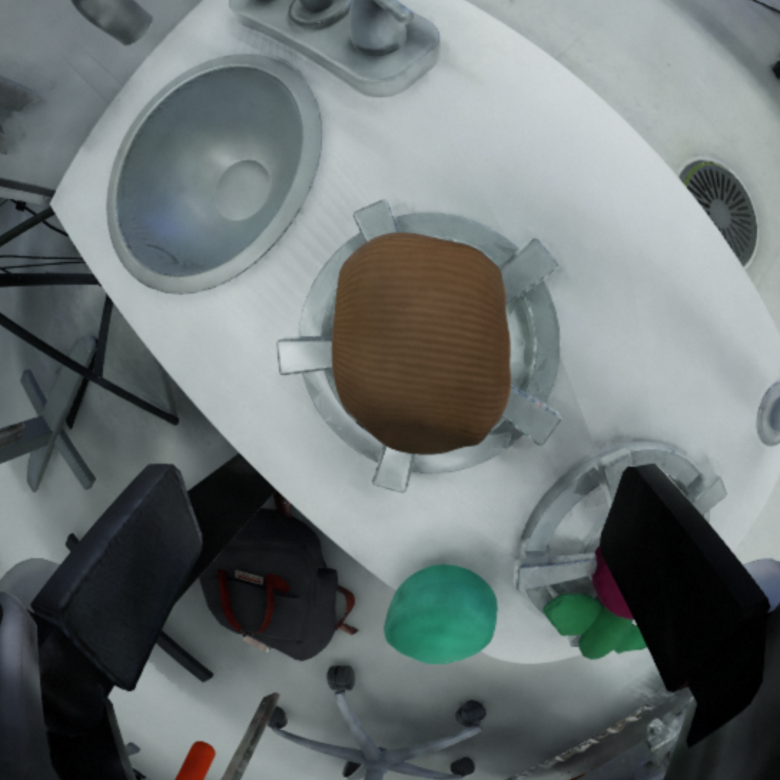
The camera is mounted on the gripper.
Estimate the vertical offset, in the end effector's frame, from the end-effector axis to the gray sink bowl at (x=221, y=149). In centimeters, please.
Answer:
It's 12.2 centimeters up in the gripper's frame.
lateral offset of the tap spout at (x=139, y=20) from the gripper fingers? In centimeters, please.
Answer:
Looks like 11.3 centimeters to the left.
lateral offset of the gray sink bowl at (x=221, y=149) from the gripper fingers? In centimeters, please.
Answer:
Looks like 13.7 centimeters to the left.
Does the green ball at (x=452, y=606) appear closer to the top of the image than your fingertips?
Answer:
No.
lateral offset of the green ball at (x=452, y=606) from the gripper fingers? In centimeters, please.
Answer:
Looks like 2.5 centimeters to the right.
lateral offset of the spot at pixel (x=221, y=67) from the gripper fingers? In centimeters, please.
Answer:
Looks like 11.7 centimeters to the left.
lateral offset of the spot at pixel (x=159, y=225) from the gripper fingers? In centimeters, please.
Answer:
Looks like 17.7 centimeters to the left.
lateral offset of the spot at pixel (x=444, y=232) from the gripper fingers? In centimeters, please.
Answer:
Looks like 2.0 centimeters to the right.
